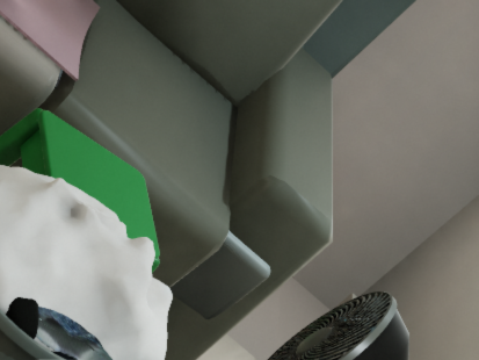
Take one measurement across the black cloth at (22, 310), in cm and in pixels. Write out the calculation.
Actual size ≈ 4.6 cm
Opposite edges: (12, 302), (38, 323)
Size in the image = √((38 − 12)² + (323 − 302)²) = 33 px
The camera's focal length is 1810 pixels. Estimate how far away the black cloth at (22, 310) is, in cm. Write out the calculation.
Distance from the camera = focal length × actual size / size in the image = 1810 × 4.6 / 33 = 252.3 cm
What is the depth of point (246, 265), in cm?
367.0
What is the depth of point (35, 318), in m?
2.41
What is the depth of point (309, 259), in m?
3.71
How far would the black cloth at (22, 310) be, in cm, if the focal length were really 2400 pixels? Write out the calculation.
Distance from the camera = focal length × actual size / size in the image = 2400 × 4.6 / 33 = 334.5 cm
